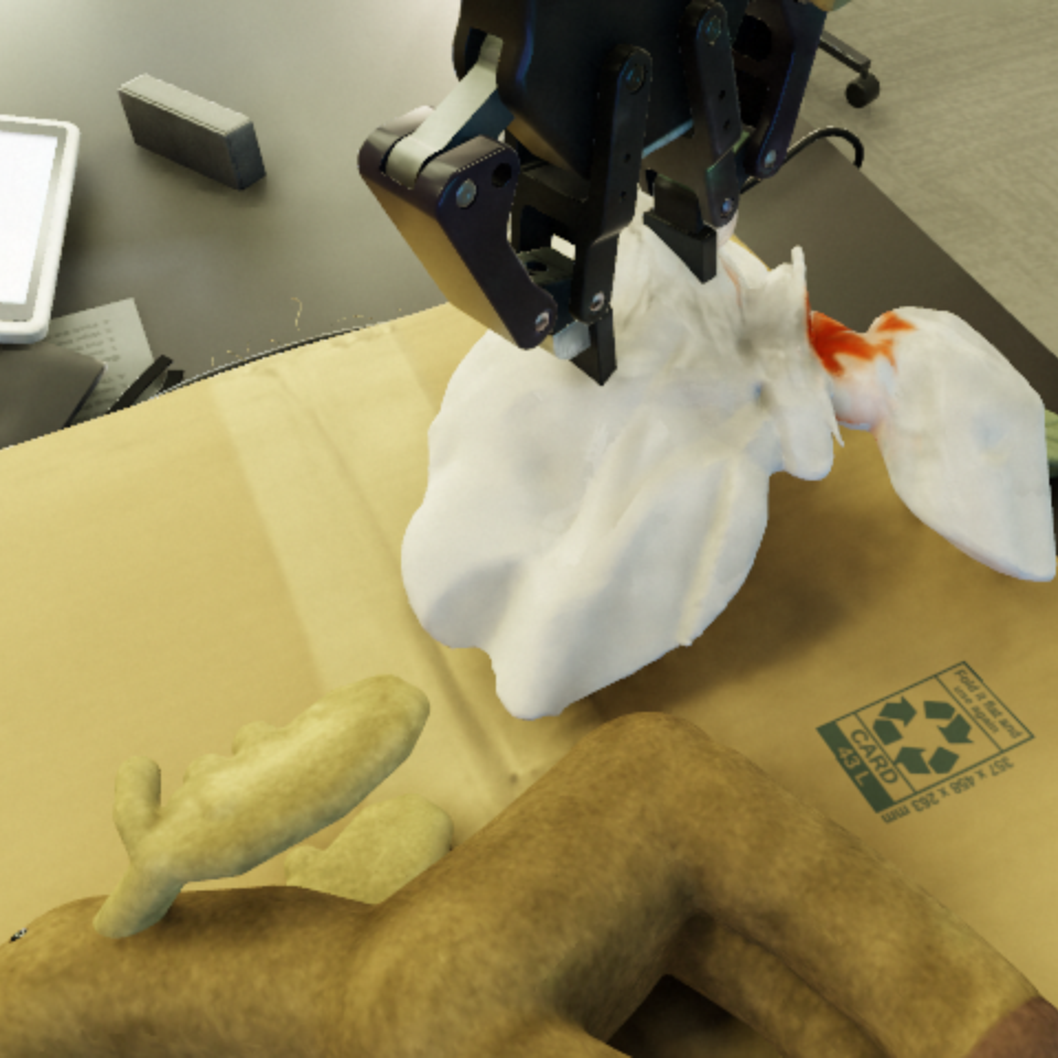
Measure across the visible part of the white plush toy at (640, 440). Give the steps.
Actual size ≈ 15.8 cm
Opposite edges: (423, 500), (991, 345)
Size in pixels = √((991 − 423)² + (500 − 345)²) = 589 px
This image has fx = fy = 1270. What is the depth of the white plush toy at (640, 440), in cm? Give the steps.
Distance = focal length × actual size ÷ size in pixels = 1270 × 15.8 ÷ 589 = 34.1 cm
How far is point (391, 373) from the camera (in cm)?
44.0
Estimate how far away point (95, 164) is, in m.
1.022
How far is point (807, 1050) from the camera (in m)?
0.261
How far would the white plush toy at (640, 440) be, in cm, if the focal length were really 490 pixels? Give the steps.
Distance = focal length × actual size ÷ size in pixels = 490 × 15.8 ÷ 589 = 13.1 cm
